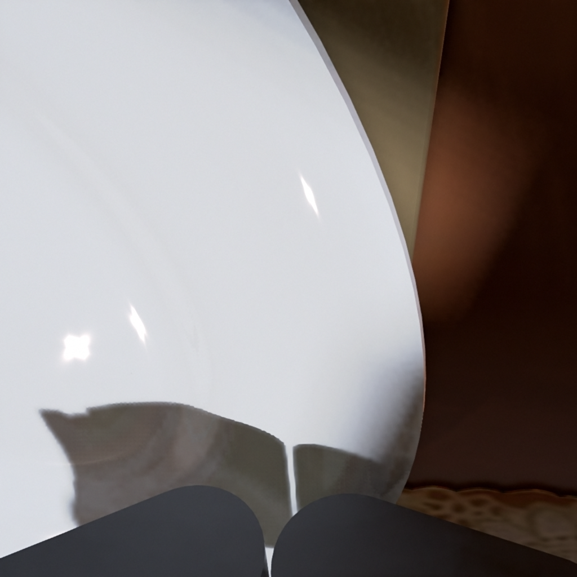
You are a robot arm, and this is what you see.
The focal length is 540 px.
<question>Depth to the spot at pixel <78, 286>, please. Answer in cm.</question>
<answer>11.5 cm</answer>
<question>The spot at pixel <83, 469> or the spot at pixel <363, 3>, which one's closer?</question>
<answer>The spot at pixel <363, 3></answer>
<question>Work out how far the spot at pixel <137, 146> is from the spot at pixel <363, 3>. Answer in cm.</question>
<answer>3.6 cm</answer>
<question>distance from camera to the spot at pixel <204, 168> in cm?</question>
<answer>7.4 cm</answer>
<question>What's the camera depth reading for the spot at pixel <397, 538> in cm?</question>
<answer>8.5 cm</answer>
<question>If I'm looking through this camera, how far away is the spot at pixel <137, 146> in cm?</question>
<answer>7.6 cm</answer>
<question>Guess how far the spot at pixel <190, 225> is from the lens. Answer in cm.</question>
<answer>8.3 cm</answer>
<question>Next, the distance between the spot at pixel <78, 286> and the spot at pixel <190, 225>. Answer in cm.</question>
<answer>4.4 cm</answer>
